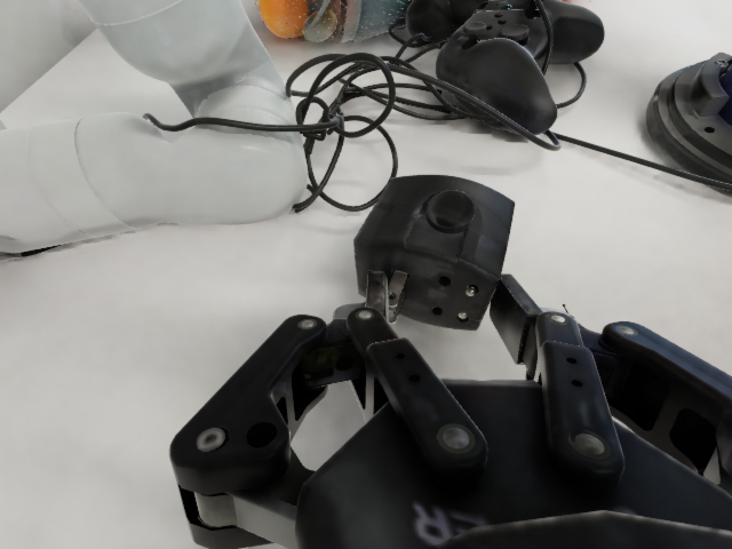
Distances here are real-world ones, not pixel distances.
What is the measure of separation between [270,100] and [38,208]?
15.3 centimetres

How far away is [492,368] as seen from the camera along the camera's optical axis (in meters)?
0.193

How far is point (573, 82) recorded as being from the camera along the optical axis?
33.1 cm

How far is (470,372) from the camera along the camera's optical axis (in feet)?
0.631

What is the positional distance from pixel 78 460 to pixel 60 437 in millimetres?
18

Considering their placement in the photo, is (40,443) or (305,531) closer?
(305,531)

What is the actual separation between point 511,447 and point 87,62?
0.575m

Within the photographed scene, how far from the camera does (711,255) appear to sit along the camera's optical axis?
0.220m

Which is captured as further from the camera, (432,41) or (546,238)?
(432,41)

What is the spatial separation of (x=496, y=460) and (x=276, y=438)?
44mm

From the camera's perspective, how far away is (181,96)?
9.88 inches

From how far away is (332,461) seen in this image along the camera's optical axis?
76 millimetres

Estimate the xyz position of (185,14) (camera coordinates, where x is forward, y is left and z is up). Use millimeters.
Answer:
(169, 80, 116)

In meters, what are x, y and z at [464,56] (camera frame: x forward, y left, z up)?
(0.281, -0.074, 0.162)

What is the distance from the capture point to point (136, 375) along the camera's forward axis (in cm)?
20.7

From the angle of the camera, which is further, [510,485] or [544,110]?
[544,110]

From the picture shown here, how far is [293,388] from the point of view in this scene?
0.405 feet

